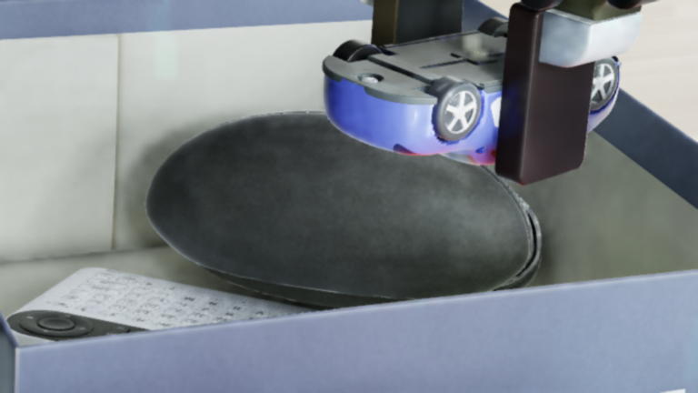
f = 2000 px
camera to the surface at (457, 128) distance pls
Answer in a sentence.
The depth is 40.0 centimeters.
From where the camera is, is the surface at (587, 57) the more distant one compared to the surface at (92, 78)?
no
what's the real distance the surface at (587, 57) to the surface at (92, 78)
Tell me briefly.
approx 46.3 centimeters
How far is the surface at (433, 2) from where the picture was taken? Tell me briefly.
42.9 centimeters.
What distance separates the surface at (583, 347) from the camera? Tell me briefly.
59.3 centimeters or so.
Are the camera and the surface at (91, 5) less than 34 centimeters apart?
no
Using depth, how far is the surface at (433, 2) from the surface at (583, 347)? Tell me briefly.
~19.2 centimeters
